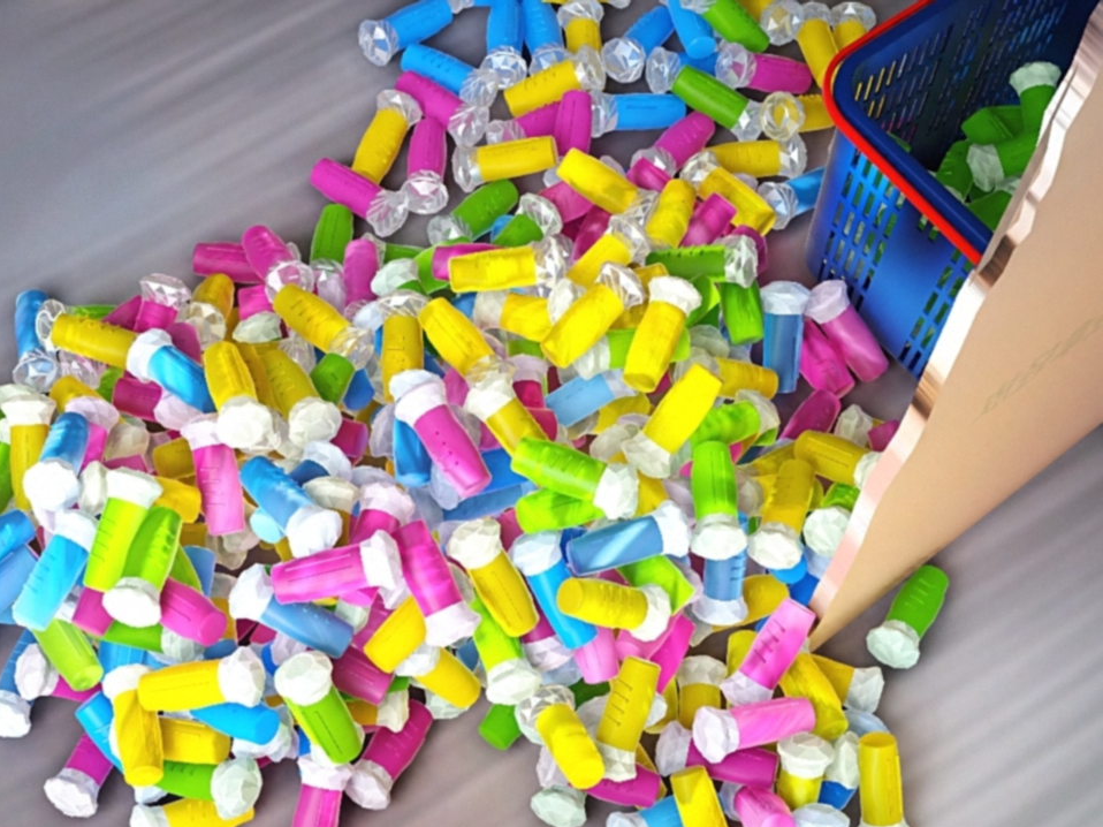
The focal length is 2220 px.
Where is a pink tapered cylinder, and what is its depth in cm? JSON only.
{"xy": [366, 197], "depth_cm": 117.7}
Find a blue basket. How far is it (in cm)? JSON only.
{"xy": [897, 290], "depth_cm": 112.6}
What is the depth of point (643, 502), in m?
1.03
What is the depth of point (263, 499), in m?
0.97
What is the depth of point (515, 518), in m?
1.00
